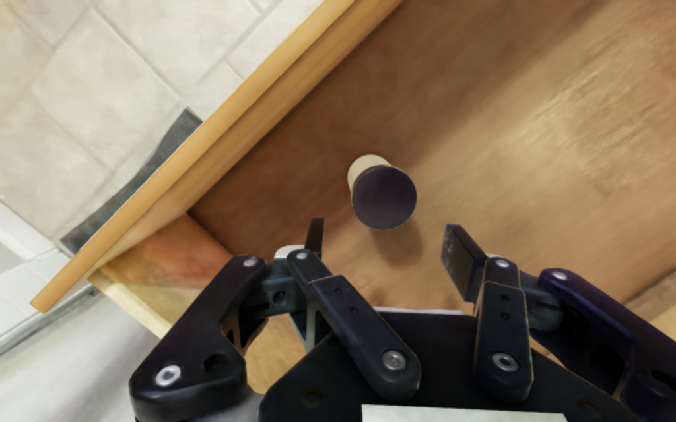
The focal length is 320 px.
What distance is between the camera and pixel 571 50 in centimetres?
27.3

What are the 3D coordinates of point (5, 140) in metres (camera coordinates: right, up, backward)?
(-0.934, 0.198, -0.899)

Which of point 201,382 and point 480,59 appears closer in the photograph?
point 201,382

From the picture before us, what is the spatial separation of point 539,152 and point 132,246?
1.141ft

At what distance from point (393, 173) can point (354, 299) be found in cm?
13.4

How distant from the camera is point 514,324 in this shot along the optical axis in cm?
8.4

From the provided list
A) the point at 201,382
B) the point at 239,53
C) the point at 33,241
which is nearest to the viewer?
the point at 201,382

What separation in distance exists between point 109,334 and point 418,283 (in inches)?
34.61

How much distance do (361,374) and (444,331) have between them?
2.9 cm

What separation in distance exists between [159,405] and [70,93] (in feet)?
3.658

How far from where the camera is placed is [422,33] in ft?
0.876

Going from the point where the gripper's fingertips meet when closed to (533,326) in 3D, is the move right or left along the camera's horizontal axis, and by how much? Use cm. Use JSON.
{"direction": "right", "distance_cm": 5.0}

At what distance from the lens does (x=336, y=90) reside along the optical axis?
27.8cm

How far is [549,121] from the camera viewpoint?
28.9 centimetres

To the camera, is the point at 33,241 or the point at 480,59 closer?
the point at 480,59

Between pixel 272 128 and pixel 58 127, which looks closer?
pixel 272 128

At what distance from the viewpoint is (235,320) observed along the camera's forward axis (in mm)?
96

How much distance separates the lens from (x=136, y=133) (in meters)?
0.897

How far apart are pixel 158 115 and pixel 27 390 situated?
68.4 centimetres

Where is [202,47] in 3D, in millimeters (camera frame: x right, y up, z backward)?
(-354, 430, -839)

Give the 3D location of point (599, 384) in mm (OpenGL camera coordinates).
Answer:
(80, -53, -98)

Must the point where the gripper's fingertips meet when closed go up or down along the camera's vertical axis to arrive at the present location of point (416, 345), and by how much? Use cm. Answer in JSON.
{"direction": "down", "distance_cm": 2.4}

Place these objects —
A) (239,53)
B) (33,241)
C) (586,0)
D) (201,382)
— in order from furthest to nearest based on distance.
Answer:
1. (33,241)
2. (239,53)
3. (586,0)
4. (201,382)

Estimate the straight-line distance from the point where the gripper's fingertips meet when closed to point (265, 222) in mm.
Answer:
168

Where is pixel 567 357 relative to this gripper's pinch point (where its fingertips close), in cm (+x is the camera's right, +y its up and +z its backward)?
(5.5, -3.8, 6.2)

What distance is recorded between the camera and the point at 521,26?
0.267 metres

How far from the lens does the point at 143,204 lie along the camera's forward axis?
165mm
